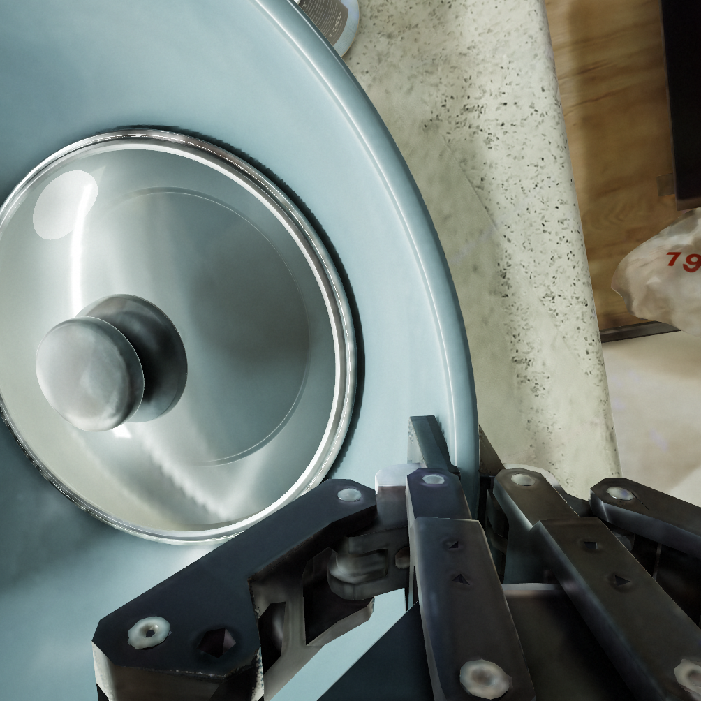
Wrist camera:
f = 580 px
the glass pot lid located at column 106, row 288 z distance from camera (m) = 0.240
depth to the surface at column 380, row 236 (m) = 0.189
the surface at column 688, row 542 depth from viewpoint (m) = 0.106
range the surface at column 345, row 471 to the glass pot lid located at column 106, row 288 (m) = 0.126
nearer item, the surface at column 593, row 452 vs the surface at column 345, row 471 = surface at column 345, row 471
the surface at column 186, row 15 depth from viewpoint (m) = 0.173
